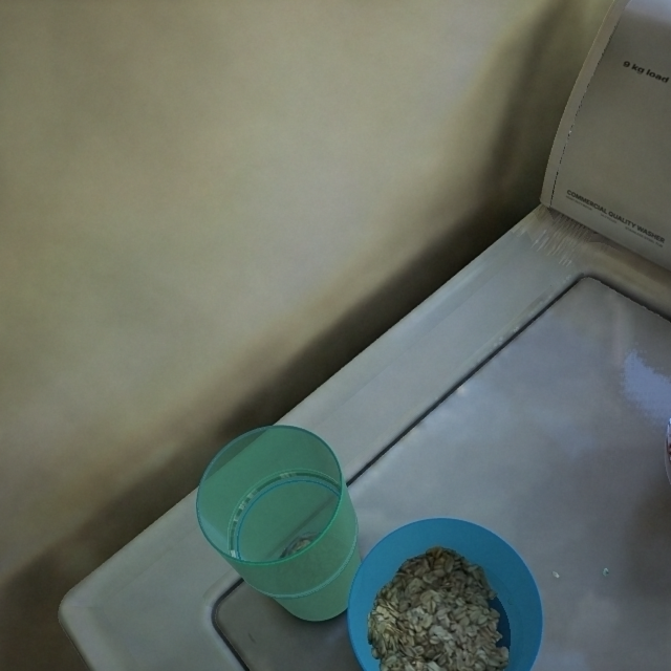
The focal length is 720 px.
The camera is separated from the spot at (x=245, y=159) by 0.505 m.
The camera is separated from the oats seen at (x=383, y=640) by 0.460 m.
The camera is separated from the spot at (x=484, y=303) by 0.645 m.
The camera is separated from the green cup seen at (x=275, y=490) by 0.484 m.
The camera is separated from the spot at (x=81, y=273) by 0.466 m.
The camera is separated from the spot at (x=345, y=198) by 0.600 m.
